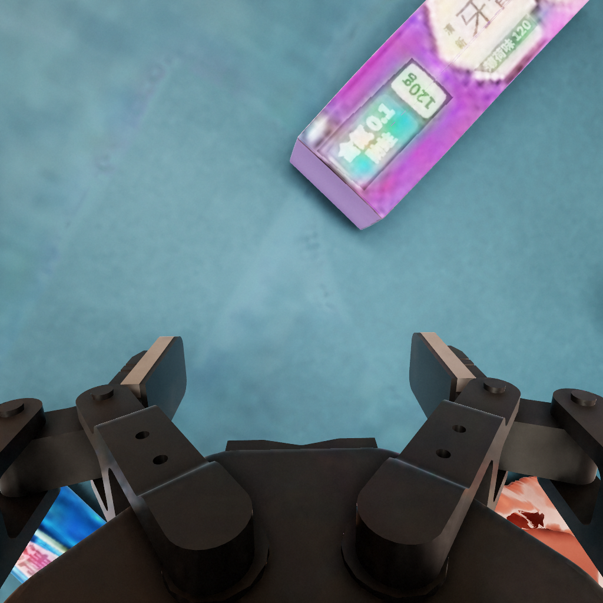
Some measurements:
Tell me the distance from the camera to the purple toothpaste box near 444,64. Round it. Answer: Roughly 19 centimeters.
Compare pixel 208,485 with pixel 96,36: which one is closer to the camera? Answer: Pixel 208,485.
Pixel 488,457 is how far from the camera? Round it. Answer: Roughly 7 centimeters.
